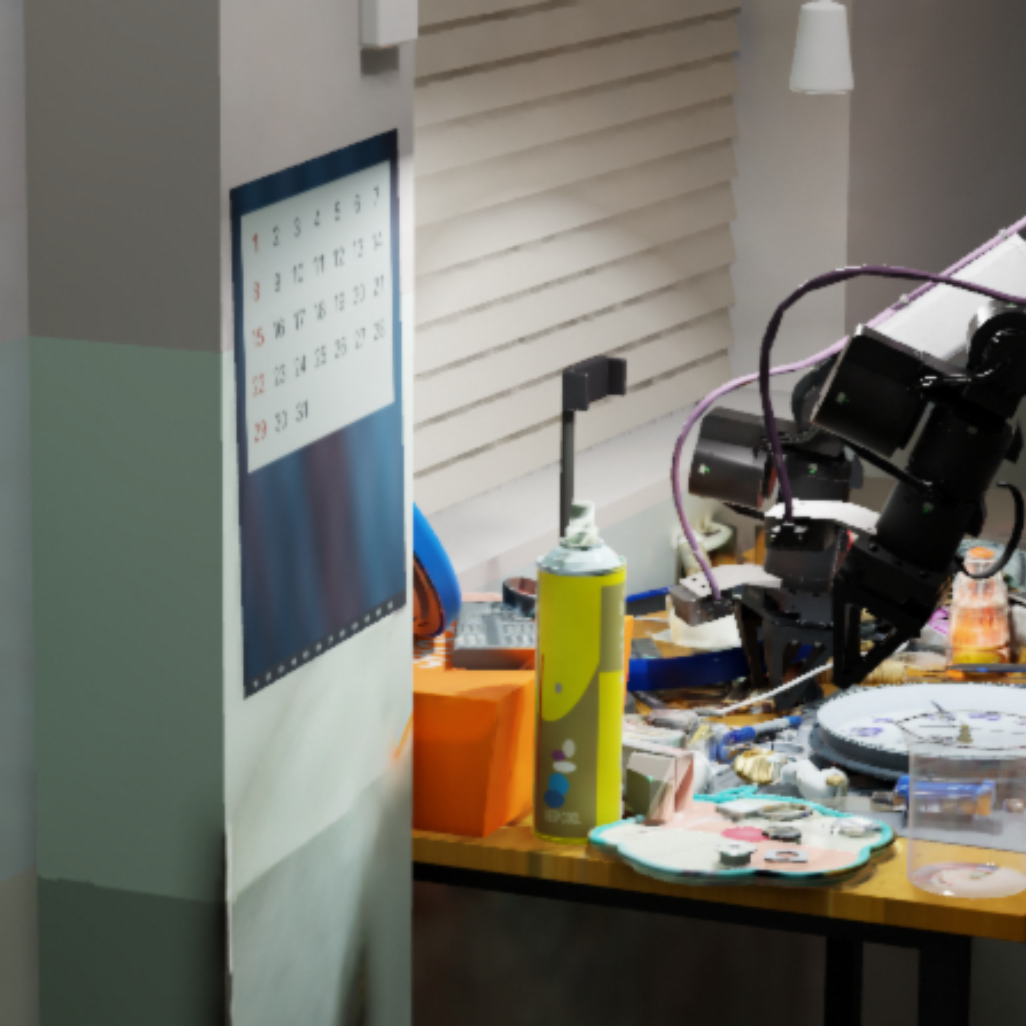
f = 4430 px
Question: How far from the camera would you say the yellow spray can at pixel (584,726) is? Give it in feet. Roughly is fine.
Answer: 10ft.

Question: Is the yellow spray can at pixel (584,726)'s width bigger than 0.1ft? Return a boolean.
Answer: True

